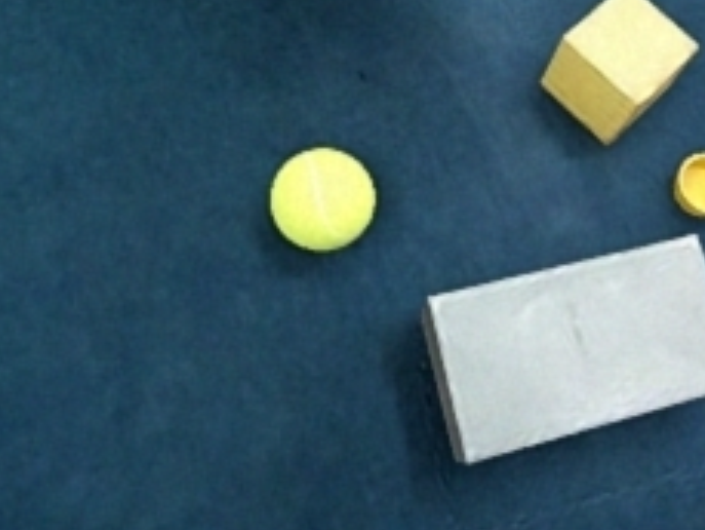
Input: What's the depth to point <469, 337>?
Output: roughly 408 mm
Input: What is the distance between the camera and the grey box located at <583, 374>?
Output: roughly 399 mm
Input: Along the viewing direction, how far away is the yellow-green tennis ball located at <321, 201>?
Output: roughly 433 mm
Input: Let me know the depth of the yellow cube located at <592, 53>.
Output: roughly 439 mm
